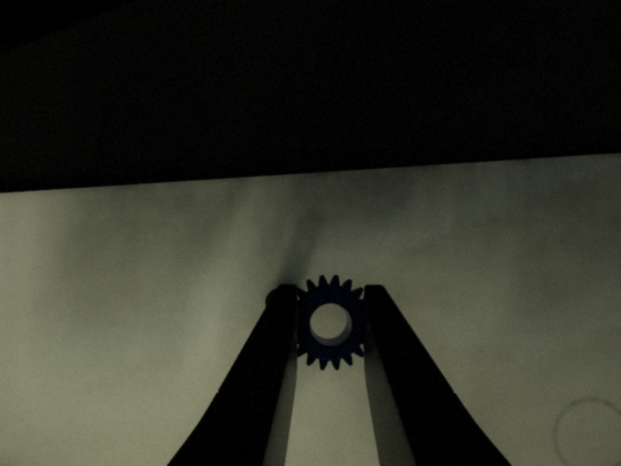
How far apart, point to point, are point (117, 421) and point (316, 460)?
A. 6.1cm
B. 13.0cm
C. 27.7cm
A. 6.1cm
Let me know whether point (117, 421) is farther from the camera than 10cm.
A. Yes
B. No
A. Yes
Give me the depth of point (516, 273).
A. 18.7cm
B. 38.9cm
A. 18.7cm
how far away is point (271, 112) from the camera in this shot
A. 19.7cm
B. 12.4cm
A. 19.7cm
